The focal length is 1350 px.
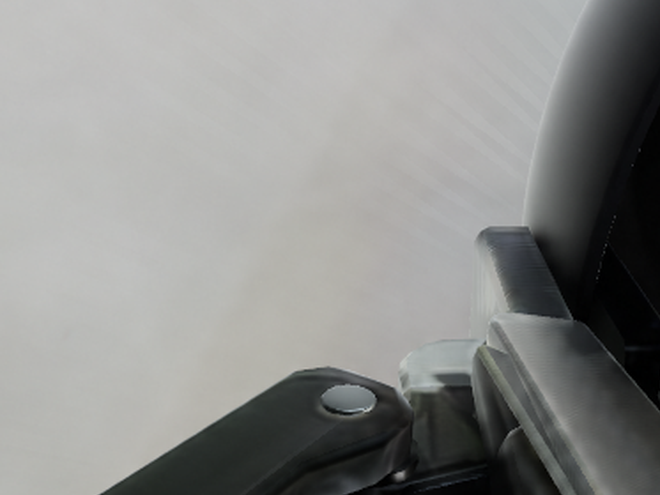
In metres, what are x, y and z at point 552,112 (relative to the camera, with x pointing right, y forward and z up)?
(0.028, 0.167, 0.017)

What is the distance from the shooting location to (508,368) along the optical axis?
0.11 meters

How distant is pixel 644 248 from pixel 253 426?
0.12m

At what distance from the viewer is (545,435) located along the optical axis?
10.2cm

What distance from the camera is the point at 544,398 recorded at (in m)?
0.11

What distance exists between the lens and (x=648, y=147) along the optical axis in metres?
0.22

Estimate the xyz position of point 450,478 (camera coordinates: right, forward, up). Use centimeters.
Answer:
(1.1, 12.1, -2.0)

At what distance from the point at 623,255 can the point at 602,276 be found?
0.07 meters

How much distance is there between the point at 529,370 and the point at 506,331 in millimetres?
11

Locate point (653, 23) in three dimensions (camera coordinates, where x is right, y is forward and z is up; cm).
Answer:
(3.5, 14.3, 2.4)

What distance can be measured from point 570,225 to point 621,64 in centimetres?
1.9

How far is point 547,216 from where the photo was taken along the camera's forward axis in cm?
16.0

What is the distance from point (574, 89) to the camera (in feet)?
0.52

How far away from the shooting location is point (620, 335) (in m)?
0.14

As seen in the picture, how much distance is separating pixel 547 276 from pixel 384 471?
4.4 cm

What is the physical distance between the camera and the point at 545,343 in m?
0.12

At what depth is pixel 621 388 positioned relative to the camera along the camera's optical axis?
0.11 m
